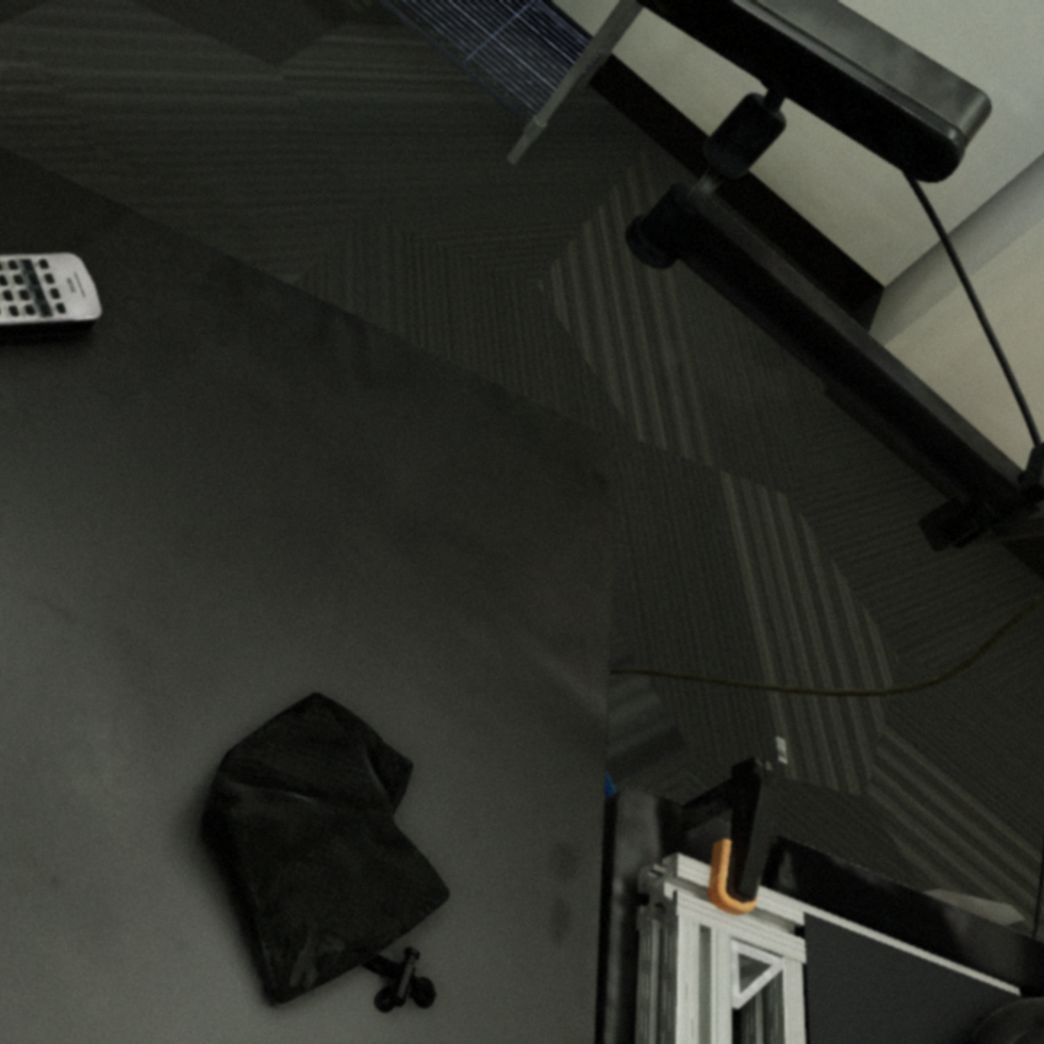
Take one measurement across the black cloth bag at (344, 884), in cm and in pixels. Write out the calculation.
Real span ≈ 15.0 cm
Opposite edges: (275, 716), (394, 1005)
Span in the image = √((394 - 275)² + (1005 - 716)²) = 313 px
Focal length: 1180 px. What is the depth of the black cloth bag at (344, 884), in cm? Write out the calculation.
Distance = focal length · real span / span in the image = 1180 · 15.0 / 313 = 56.5 cm
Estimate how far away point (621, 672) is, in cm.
126.3
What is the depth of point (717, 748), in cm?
193.5
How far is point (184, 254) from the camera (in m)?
0.75
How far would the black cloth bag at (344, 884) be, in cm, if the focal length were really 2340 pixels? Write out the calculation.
Distance = focal length · real span / span in the image = 2340 · 15.0 / 313 = 112.1 cm
